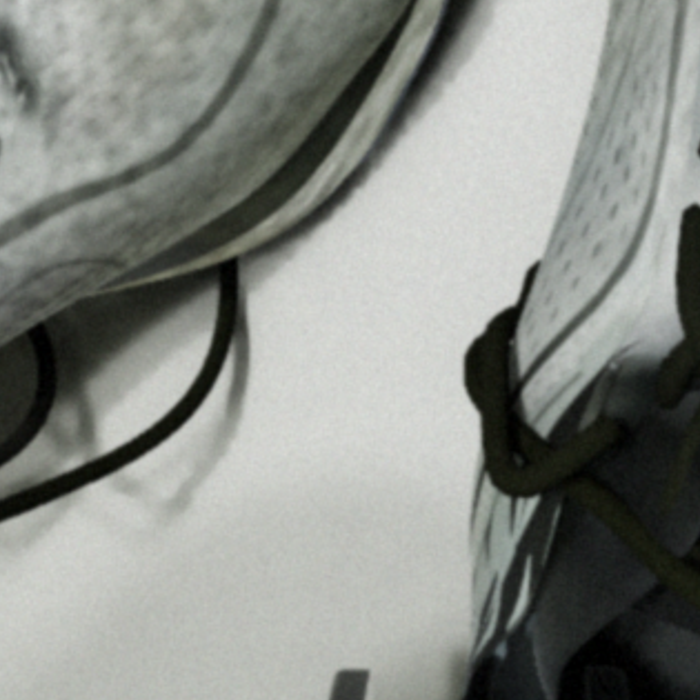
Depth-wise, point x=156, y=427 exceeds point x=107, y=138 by 4.7 cm.
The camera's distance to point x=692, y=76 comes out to 14.8 cm.
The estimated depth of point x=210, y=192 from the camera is 20.9 cm.
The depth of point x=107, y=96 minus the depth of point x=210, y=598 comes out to -8.9 cm.
